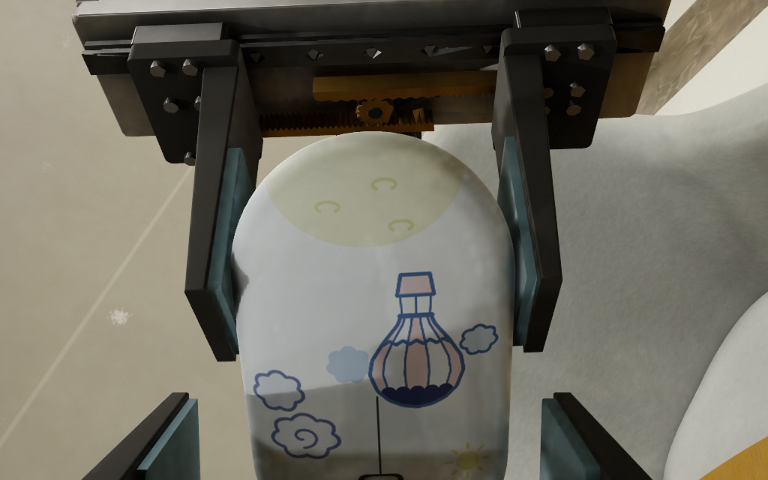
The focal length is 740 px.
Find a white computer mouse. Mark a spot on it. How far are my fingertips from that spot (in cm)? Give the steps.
Where the fingertips would meet: pixel (371, 454), depth ≈ 17.9 cm
White computer mouse: pixel (428, 260), depth ≈ 14.5 cm
Forward = object depth - fingertip depth = 14.5 - 17.9 = -3.4 cm
Right of the fingertips ≈ 1.2 cm
Down from the fingertips ≈ -4.7 cm
Total distance = √(forward² + right² + down²) = √((-3.4)² + 1.2² + (-4.7)²) = 5.9 cm
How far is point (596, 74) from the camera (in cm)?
18.7
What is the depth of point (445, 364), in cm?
15.4
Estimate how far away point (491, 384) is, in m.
0.16
